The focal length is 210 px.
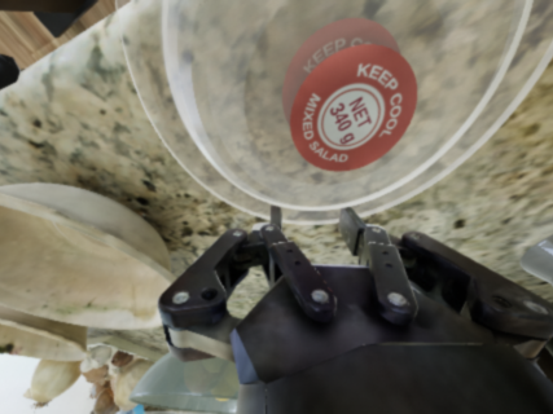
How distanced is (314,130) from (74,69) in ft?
0.464

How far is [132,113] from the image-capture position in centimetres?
13.0

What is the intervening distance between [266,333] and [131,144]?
0.154 metres

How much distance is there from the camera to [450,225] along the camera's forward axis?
19.4 centimetres

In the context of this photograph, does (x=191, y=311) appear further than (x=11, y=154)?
No

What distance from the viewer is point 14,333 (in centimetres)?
33.6

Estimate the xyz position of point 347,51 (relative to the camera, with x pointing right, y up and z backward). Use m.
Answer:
(0.026, 0.057, -0.076)

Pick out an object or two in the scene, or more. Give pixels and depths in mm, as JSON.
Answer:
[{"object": "garlic bulb", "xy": [87, 365], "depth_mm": 394}, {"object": "beige bowl", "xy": [73, 249], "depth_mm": 226}]

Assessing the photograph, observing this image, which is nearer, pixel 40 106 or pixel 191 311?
pixel 191 311

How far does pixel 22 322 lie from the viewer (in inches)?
9.60

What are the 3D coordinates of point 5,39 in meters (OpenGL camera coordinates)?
(-1.119, 0.693, -0.809)

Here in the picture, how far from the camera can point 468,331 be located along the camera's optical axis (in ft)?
0.220

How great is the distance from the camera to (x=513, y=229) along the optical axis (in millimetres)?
195

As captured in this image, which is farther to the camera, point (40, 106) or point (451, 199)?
point (451, 199)

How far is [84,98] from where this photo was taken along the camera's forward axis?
0.124 metres

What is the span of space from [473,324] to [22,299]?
1.173 ft

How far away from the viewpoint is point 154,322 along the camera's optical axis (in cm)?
21.8

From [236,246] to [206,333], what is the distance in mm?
43
